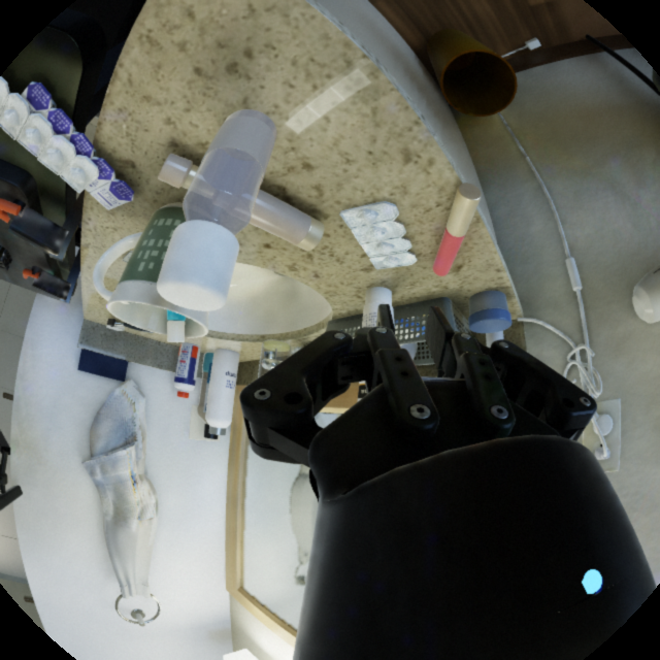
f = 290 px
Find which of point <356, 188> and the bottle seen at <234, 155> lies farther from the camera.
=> point <356, 188>
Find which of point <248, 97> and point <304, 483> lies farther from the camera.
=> point <304, 483>
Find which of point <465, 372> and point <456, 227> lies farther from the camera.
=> point <456, 227>
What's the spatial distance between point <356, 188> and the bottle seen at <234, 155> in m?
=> ~0.105m
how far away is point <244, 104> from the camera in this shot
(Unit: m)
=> ~0.127m
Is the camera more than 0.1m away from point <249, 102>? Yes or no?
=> yes
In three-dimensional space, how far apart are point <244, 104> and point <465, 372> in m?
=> ~0.181m
